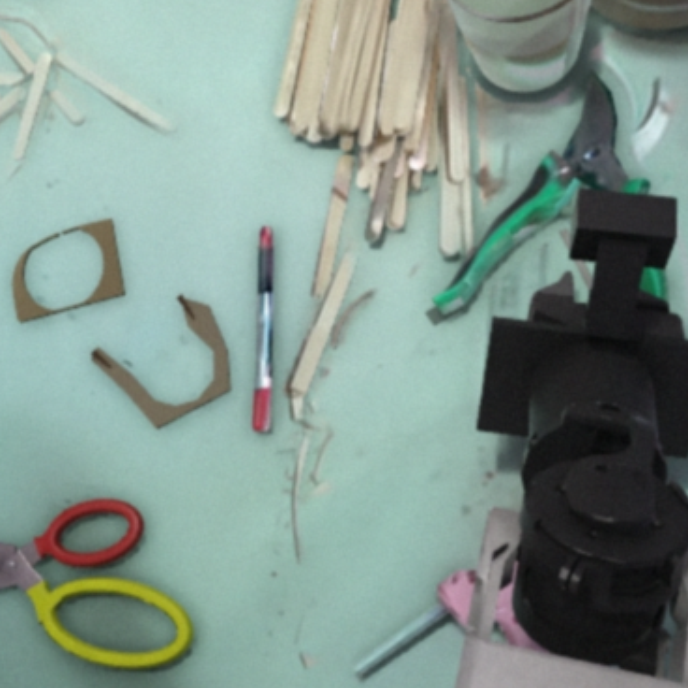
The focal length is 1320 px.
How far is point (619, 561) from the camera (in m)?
0.498
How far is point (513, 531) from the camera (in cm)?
53.7
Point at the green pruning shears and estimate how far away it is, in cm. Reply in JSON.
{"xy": [589, 167], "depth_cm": 73.0}
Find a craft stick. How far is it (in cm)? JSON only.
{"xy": [358, 85], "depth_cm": 77.5}
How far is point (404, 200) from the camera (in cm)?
75.9
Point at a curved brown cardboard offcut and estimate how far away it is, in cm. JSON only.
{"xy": [206, 326], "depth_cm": 77.6}
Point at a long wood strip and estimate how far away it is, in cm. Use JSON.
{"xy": [326, 307], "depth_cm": 76.0}
